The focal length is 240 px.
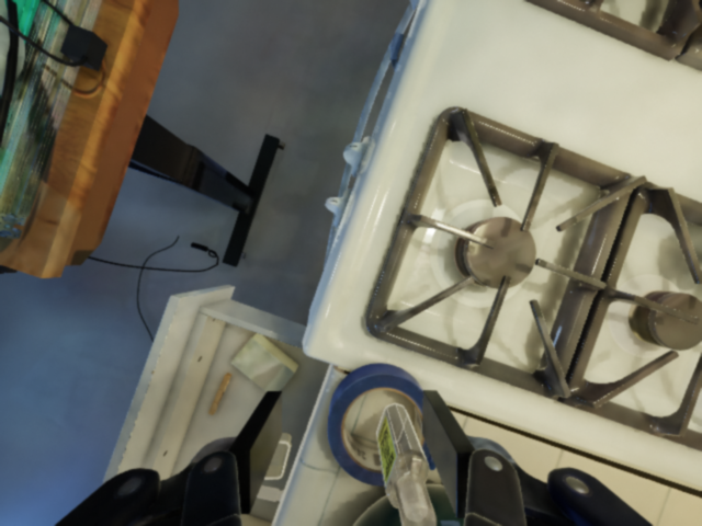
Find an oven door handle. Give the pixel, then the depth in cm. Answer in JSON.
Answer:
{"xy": [368, 111], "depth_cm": 42.7}

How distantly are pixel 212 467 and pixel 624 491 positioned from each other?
434 millimetres

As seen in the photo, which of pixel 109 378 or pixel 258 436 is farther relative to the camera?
pixel 109 378

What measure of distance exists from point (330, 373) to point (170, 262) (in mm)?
1281

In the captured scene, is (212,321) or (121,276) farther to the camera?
(121,276)

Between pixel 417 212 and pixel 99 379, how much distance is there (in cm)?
173.4

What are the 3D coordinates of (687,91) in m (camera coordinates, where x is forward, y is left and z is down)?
(0.272, -0.385, -0.196)

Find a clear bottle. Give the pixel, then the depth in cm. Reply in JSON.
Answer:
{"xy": [394, 450], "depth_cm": 19.8}

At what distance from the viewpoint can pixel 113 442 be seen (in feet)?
3.876

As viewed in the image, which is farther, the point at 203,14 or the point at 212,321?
the point at 203,14

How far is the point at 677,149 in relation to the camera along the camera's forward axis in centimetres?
27.2

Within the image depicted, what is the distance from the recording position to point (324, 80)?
119.5 centimetres

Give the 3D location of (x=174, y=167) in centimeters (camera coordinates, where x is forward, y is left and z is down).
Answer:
(63.9, 47.3, -25.8)

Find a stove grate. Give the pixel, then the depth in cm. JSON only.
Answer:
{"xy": [648, 197], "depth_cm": 25.7}

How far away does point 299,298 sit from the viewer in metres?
1.195

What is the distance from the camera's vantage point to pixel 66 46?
1.128 feet

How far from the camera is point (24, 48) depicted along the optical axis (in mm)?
337

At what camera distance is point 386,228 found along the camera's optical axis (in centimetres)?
26.2

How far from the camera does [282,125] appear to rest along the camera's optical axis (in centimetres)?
119.2

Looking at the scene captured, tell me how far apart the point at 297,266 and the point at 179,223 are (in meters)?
0.628

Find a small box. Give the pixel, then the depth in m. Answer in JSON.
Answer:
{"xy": [271, 364], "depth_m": 0.402}
